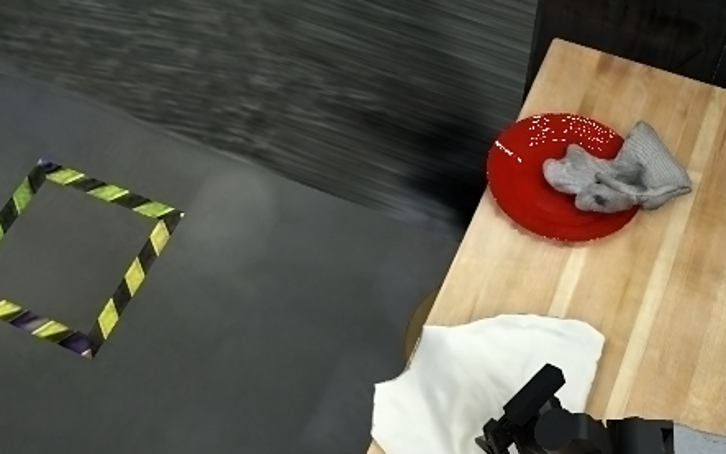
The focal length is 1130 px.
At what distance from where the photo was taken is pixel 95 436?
108.73 inches

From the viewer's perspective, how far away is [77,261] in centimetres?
304.5

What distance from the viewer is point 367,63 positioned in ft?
11.310

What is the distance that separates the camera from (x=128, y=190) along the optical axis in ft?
10.422

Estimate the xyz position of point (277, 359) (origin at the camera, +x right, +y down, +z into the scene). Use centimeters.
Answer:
(-21.8, 33.9, 288.4)

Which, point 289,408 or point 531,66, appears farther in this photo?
point 289,408

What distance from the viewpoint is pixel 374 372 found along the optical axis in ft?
9.402

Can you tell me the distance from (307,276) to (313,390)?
0.338 m

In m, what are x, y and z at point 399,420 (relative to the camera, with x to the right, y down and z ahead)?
(0.054, 0.289, 1.692)

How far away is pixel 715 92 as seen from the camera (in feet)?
6.714

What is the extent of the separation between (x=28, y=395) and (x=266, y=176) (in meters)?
0.892

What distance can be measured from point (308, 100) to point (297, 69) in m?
0.128

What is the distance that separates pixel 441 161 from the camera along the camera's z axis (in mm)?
3240

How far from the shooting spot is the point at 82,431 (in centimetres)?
276.9

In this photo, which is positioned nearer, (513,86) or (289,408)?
(289,408)

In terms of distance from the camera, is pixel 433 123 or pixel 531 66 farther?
pixel 433 123

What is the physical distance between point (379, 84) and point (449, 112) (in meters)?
0.232
